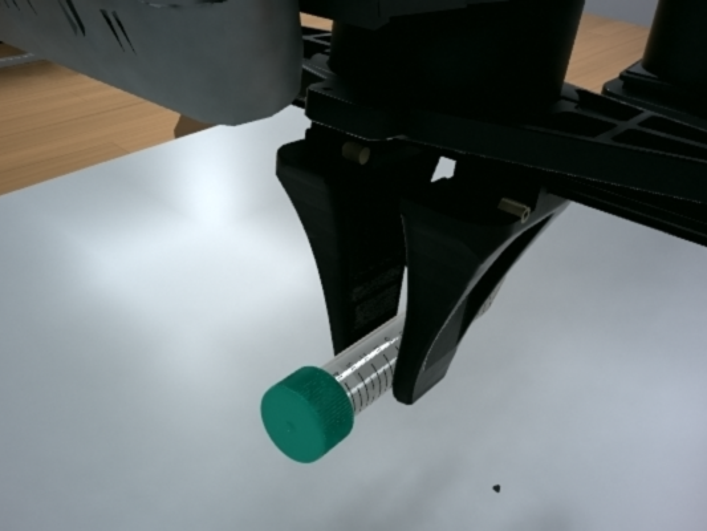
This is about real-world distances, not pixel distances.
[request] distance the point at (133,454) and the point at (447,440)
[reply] 11.4 centimeters
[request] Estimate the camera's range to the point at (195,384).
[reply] 26.7 centimeters
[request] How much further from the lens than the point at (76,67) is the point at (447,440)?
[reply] 13.1 centimeters
